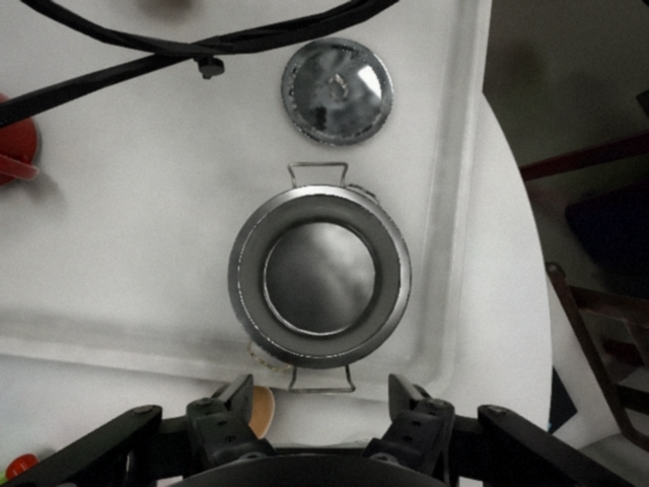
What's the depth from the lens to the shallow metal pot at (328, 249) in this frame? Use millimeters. Close to 206 millimeters.
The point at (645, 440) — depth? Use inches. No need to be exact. Somewhere near 25 inches.
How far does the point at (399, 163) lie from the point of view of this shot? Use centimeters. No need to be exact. The camera is 27 centimeters from the point at (399, 163).
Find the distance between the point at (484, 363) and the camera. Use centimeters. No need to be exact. I'd estimate 27 centimeters.
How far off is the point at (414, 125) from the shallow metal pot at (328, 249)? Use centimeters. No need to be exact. Looks like 16 centimeters.
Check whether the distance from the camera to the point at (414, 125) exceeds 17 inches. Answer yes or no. no
